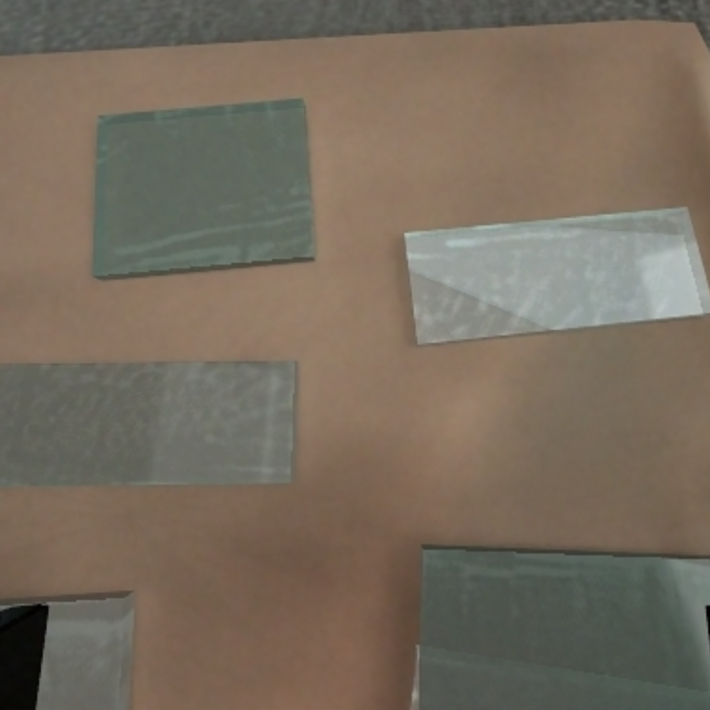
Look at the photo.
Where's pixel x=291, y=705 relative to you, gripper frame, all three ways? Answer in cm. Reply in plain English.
Looks like 2.0 centimetres to the left, 2.3 centimetres down and 1.6 centimetres forward.
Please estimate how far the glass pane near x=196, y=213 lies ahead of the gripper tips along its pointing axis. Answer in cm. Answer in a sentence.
It's 1.3 centimetres.
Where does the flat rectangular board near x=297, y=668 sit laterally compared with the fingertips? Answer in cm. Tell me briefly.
Approximately 1.9 centimetres to the left.
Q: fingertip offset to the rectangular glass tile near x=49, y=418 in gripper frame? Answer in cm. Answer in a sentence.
I'd say 7.6 centimetres to the left, 3.7 centimetres up and 1.3 centimetres forward.
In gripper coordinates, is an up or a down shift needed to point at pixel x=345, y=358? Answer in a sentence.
In the gripper's own frame, the vertical direction toward pixel x=345, y=358 is up.
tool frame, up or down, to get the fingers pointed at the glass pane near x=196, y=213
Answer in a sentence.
In the gripper's frame, pointing straight at the glass pane near x=196, y=213 requires the gripper to move up.
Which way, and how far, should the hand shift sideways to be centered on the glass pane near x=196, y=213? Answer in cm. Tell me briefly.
Around 4.7 centimetres to the left.
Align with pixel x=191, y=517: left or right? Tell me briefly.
Should be left.
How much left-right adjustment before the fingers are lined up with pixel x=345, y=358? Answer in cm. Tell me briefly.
From here, 1.0 centimetres to the left.
